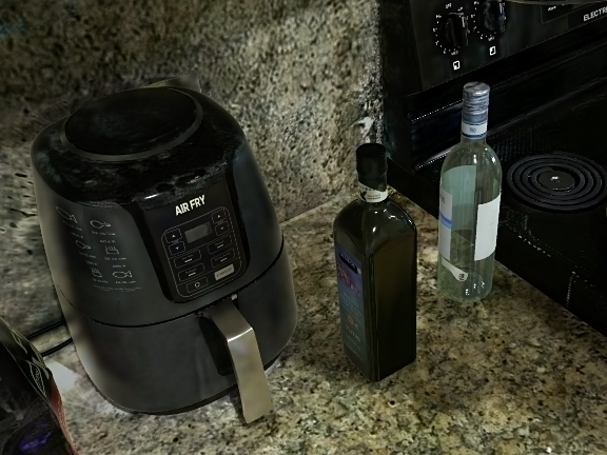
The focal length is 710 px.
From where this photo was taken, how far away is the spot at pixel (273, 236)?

The image puts the spot at pixel (273, 236) at a depth of 798mm.

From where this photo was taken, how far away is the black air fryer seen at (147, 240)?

The image puts the black air fryer seen at (147, 240) at a depth of 694mm.

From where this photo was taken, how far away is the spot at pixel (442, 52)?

The image puts the spot at pixel (442, 52) at a depth of 1024mm.

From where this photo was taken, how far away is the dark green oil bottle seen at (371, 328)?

The image puts the dark green oil bottle seen at (371, 328) at a depth of 805mm.

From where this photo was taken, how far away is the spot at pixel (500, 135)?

The image puts the spot at pixel (500, 135) at a depth of 1188mm.

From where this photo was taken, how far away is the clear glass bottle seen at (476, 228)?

The image puts the clear glass bottle seen at (476, 228) at a depth of 878mm.

